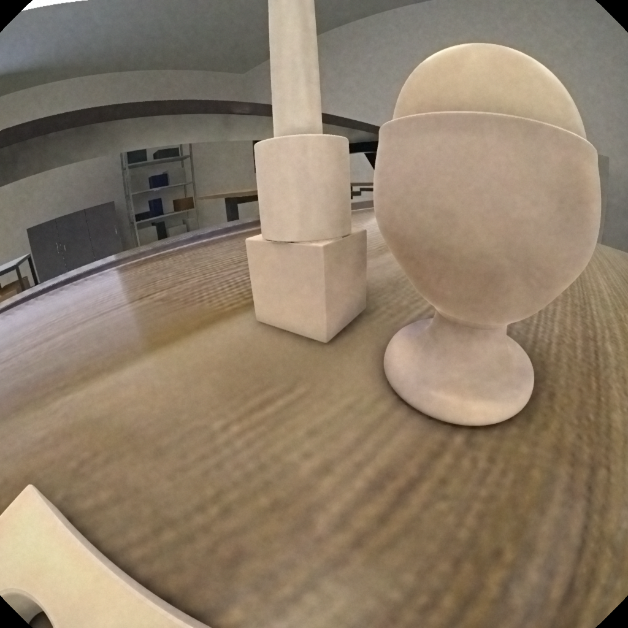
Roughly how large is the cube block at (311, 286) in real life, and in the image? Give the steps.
Physical size ≈ 3.9 cm
Endpoints: (252, 291), (365, 283)
Size in the image = sqrt((365 - 252)^2 + (291 - 283)^2) = 113 px
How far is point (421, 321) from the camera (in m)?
0.083
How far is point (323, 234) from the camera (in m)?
0.078
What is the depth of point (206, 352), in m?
0.085
